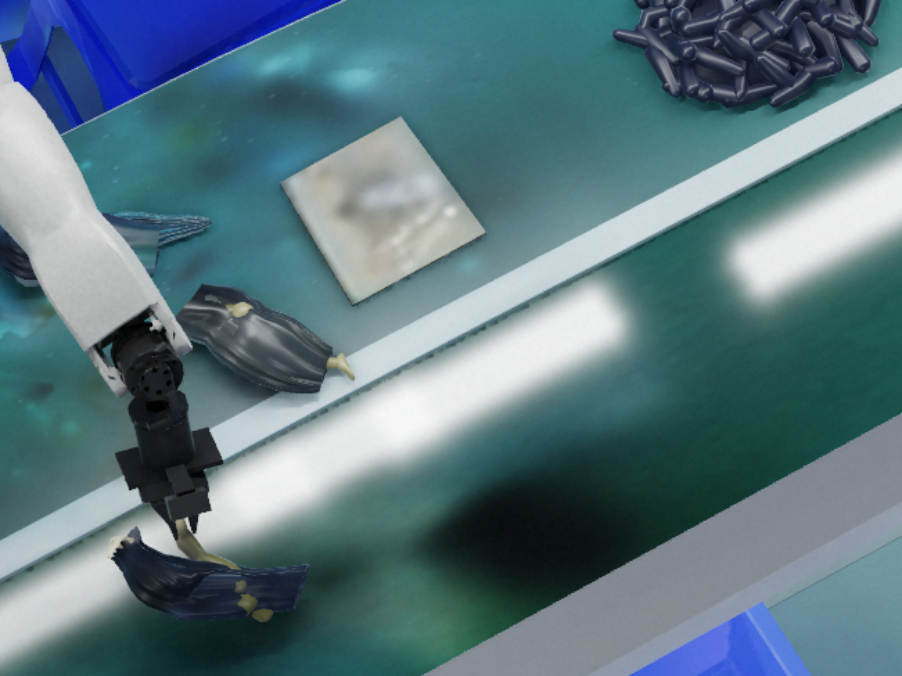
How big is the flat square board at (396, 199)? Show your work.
Actual span ≈ 16.8 cm
Edges: (315, 245), (444, 174)
Span in pixels = √((444 − 315)² + (245 − 174)²) = 147 px
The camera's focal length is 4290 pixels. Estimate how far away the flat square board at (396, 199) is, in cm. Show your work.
Depth = focal length × actual span ÷ span in pixels = 4290 × 16.8 ÷ 147 = 490.3 cm
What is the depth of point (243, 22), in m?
5.196
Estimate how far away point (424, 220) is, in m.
4.735
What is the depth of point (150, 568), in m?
4.493
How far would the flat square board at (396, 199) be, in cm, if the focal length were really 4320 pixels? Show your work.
Depth = focal length × actual span ÷ span in pixels = 4320 × 16.8 ÷ 147 = 493.7 cm
